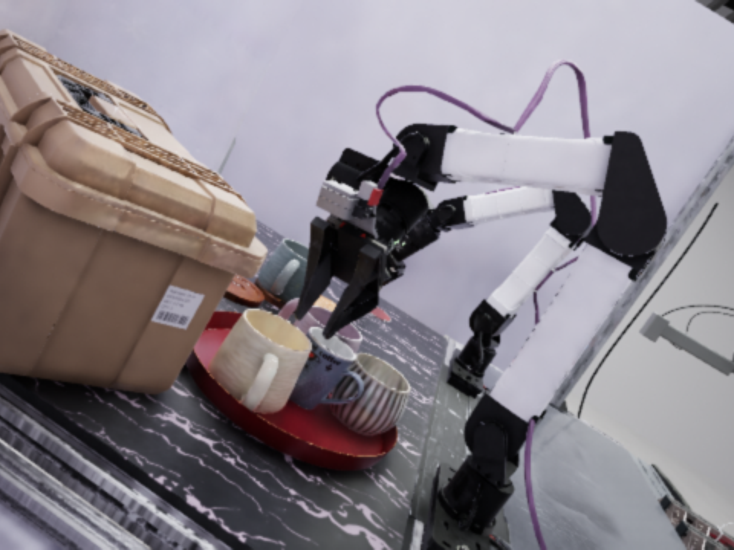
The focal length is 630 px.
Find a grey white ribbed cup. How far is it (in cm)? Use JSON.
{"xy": [379, 402], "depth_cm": 79.0}
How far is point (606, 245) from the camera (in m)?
0.636
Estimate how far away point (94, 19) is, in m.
0.952
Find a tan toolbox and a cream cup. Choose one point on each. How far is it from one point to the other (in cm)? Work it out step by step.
Tan toolbox: at (97, 220), depth: about 49.7 cm
Cream cup: at (246, 368), depth: about 70.6 cm
Gap in the image plane: about 17.3 cm
Depth gap = 70.6 - 49.7 = 20.9 cm
Straight-line distance = sqrt(gap in the image plane^2 + depth gap^2) = sqrt(17.3^2 + 20.9^2) = 27.1 cm
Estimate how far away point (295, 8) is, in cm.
158.2
